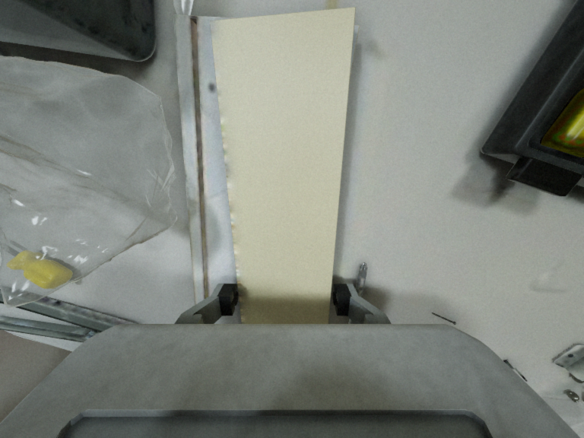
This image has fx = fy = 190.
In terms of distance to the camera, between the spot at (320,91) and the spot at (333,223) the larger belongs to the spot at (333,223).
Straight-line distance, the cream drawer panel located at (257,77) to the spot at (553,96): 15.0 cm.
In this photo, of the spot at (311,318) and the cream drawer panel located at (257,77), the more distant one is the spot at (311,318).
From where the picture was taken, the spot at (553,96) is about 9.2 cm away.
